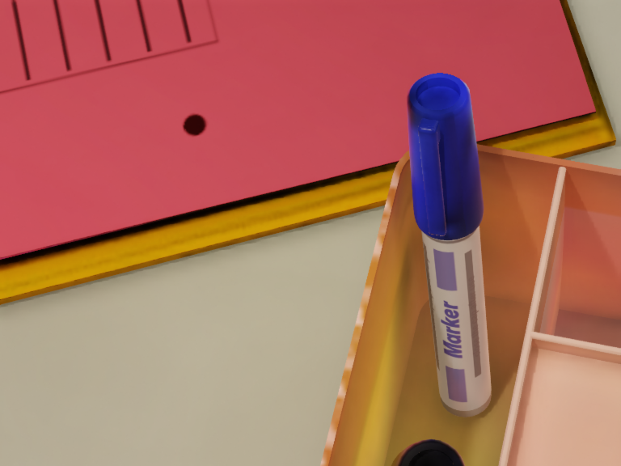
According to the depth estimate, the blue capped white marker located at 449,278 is 479 millimetres from the camera.
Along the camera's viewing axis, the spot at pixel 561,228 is 484 millimetres out.
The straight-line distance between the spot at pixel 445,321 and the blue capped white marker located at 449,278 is 19 millimetres.
